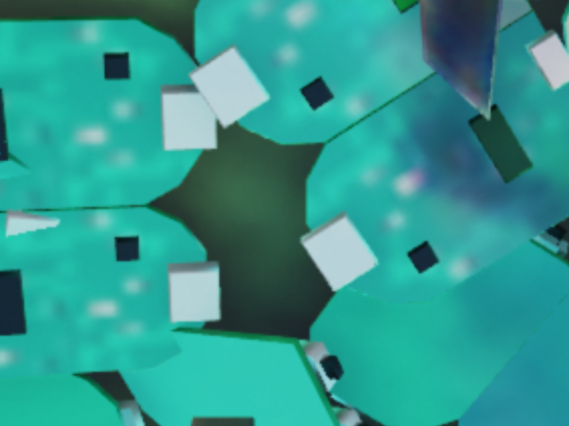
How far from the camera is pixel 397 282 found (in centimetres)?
16.2

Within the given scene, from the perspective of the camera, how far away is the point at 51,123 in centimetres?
15.9

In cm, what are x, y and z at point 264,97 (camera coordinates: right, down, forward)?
(-0.2, -1.4, 15.4)

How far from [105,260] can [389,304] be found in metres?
0.037

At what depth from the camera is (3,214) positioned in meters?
0.163

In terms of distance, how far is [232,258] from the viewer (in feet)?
0.591

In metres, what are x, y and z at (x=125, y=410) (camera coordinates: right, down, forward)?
(-0.023, 0.028, 0.185)

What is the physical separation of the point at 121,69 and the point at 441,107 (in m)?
0.039

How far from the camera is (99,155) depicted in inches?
6.34

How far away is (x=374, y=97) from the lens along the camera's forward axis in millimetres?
157

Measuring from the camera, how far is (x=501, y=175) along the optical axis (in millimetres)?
157

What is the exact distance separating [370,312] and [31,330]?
45 millimetres

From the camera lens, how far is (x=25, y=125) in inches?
6.24

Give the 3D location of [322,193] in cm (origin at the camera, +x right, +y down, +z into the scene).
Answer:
(0.5, -0.2, 15.9)

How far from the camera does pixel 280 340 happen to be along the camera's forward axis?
0.528ft
